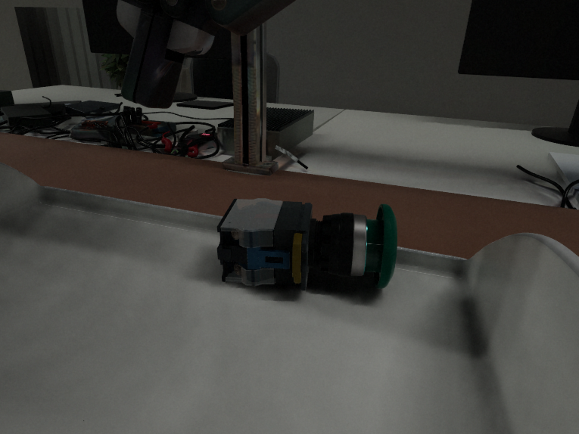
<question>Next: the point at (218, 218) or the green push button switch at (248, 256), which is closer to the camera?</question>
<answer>The green push button switch at (248, 256) sits closer.</answer>
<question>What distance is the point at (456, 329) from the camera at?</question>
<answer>Maybe 6.7 in.</answer>
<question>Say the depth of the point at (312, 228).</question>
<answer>Somewhere near 7.2 in.</answer>
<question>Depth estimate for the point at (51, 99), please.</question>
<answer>It's roughly 51.4 in from the lens.</answer>
